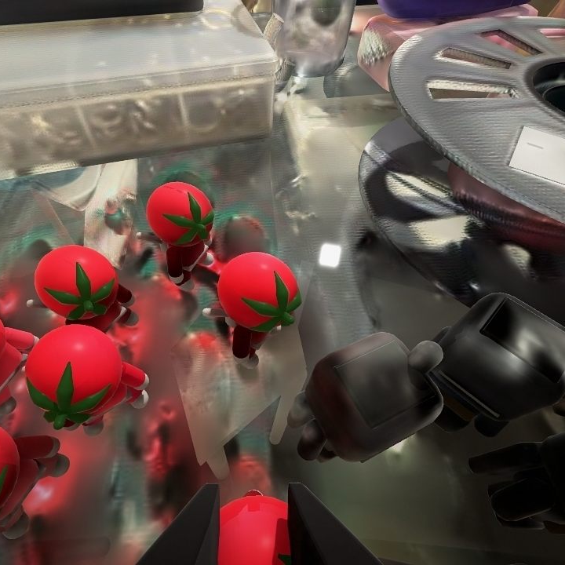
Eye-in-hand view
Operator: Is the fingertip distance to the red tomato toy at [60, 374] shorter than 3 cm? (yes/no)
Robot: no
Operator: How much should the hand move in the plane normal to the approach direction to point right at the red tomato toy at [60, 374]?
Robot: 4.9 cm left / 2.1 cm up
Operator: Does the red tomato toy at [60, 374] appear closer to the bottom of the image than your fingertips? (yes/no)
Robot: no
